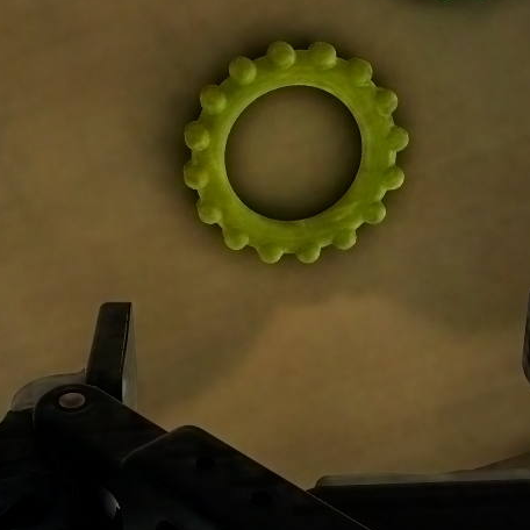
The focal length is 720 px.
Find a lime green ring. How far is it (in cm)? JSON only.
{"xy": [270, 243], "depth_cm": 22.1}
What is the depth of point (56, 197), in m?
0.225
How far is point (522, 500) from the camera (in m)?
0.090
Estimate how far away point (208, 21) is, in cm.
21.1
